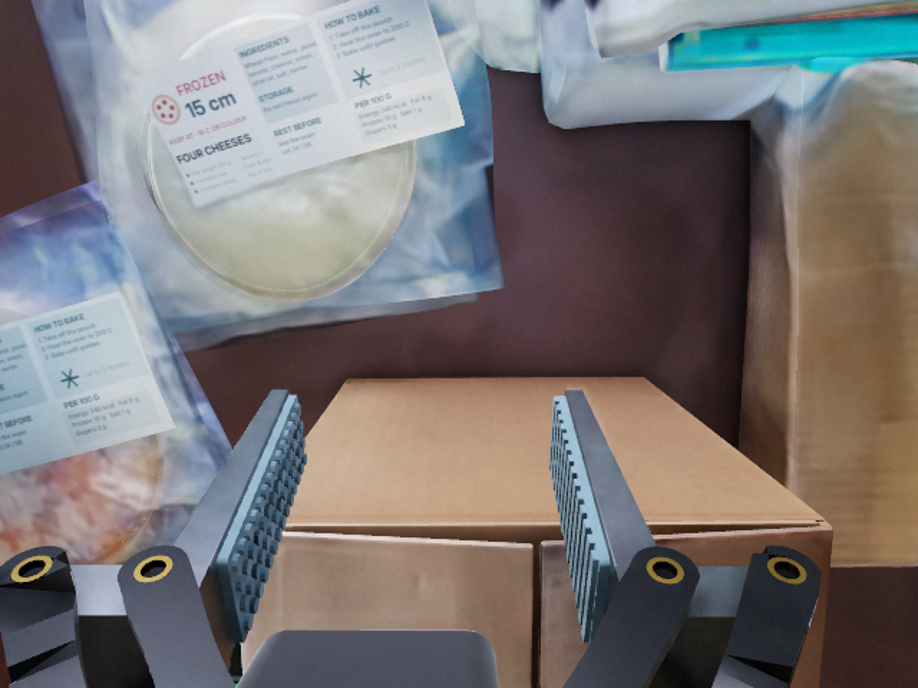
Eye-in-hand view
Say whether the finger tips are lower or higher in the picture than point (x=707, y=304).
lower
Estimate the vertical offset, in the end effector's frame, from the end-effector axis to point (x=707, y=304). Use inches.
2.0 inches down
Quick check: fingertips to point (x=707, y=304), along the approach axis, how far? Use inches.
7.8 inches
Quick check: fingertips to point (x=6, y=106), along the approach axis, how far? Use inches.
9.0 inches
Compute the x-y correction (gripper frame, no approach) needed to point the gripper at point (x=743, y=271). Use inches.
6.6 inches right, 1.3 inches down
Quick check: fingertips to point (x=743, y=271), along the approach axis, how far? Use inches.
8.0 inches
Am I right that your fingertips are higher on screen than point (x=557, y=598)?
yes
